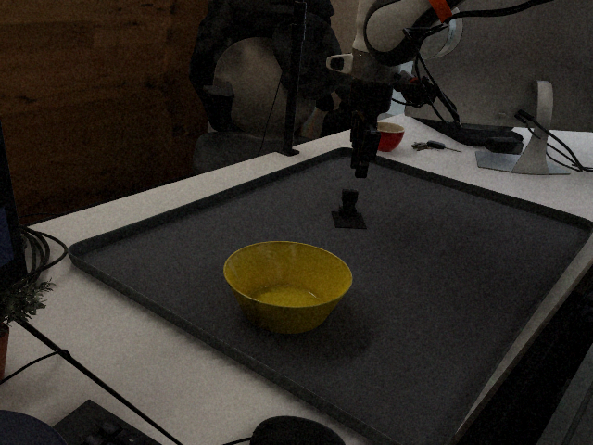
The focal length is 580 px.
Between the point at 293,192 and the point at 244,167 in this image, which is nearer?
the point at 293,192

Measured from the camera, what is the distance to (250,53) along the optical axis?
2.29 meters

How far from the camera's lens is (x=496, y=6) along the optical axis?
138.3cm

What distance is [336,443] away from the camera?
57.6cm

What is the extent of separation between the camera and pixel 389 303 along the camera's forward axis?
866 mm

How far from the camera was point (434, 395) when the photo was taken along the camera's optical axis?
0.69 m

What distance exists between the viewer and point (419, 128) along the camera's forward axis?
70.67 inches

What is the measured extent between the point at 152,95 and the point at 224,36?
0.63 m

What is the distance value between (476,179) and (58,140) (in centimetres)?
185.1

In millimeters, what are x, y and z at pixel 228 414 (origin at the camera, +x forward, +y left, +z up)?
(637, 75, -212)

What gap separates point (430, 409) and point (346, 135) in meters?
1.09

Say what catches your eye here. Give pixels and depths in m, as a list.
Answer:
- coiled black cable (43, 265): 0.857 m
- yellow bowl (309, 293): 0.864 m
- dark square plate (346, 214): 1.132 m
- keys (421, 145): 1.595 m
- power brick (505, 144): 1.612 m
- potted green plant (14, 301): 0.609 m

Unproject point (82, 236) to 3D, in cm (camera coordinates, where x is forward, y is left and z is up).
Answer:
(97.5, 36.0, -2.4)

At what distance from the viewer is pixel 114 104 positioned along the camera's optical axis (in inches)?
105.29

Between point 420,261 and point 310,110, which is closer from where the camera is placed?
point 420,261

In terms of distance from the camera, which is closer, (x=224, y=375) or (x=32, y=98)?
(x=224, y=375)

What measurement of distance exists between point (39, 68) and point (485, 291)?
2.08 m

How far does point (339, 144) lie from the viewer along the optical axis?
1.57m
